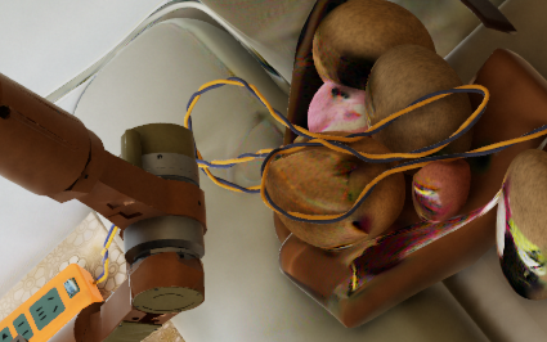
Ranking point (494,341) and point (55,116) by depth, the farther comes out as point (494,341).
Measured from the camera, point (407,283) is 2.6 m away.
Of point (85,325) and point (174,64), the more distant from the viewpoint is point (174,64).
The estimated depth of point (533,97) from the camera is 2.6 m.
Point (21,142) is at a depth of 2.2 m.
